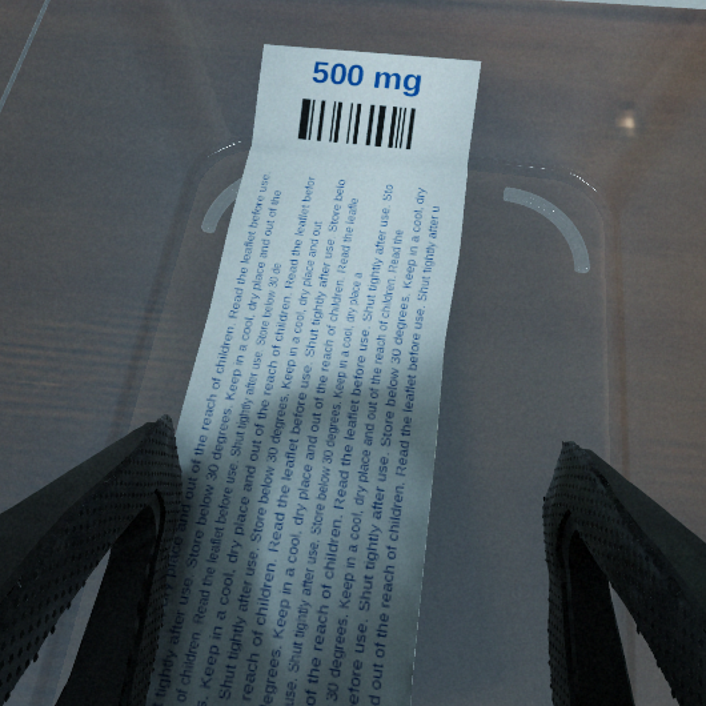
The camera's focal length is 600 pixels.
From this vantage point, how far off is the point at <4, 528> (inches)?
I'd estimate 2.5 inches.

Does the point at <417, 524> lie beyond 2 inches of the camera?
Yep

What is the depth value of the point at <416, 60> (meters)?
0.130 meters or so.

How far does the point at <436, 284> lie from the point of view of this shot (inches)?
Its depth is about 4.7 inches.

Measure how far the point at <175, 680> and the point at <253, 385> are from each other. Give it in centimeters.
About 5.1 centimeters apart.

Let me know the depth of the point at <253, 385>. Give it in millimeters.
Depth: 116 millimeters.

